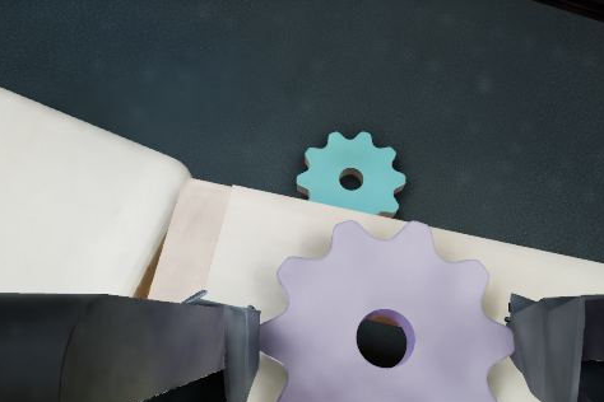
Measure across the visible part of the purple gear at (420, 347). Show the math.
Actual size ≈ 5.2 cm
Edge pixels: (260, 347), (514, 347)
Size in pixels = 514 - 260 = 254 px
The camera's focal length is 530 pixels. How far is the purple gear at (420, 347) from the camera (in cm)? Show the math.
Depth = focal length × actual size / size in pixels = 530 × 5.2 / 254 = 10.9 cm
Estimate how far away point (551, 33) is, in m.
0.293
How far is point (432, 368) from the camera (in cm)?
10.8
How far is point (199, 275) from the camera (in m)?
0.129
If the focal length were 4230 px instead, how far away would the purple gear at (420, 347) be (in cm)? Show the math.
Depth = focal length × actual size / size in pixels = 4230 × 5.2 / 254 = 86.6 cm
